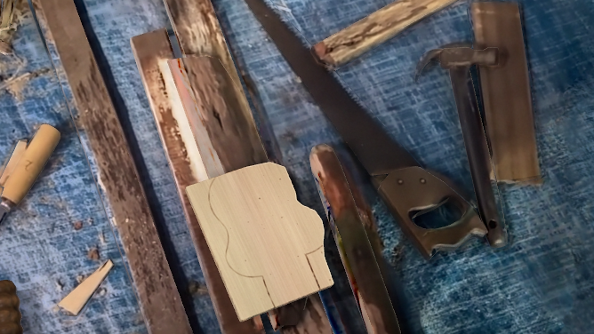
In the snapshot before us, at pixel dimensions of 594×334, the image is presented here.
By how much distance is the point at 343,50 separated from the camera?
1.453m

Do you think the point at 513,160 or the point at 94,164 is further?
the point at 513,160

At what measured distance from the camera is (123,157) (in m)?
1.342

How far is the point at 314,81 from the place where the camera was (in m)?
1.445

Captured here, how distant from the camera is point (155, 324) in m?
1.260

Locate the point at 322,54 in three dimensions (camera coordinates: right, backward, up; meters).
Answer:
(0.036, -1.445, 0.158)

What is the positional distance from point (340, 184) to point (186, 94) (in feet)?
0.777

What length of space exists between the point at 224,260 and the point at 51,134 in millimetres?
286

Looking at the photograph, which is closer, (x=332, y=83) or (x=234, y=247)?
(x=234, y=247)

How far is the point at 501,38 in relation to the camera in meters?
1.508

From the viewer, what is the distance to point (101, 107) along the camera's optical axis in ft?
4.485

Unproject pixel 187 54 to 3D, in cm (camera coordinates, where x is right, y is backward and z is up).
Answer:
(-15.2, -141.7, 15.5)

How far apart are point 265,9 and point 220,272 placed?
0.426m

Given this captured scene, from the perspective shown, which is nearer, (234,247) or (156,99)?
(234,247)

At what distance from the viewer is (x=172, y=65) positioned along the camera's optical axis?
138.5cm

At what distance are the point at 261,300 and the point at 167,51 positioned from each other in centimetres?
38.6

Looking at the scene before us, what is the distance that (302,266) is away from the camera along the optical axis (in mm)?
1279
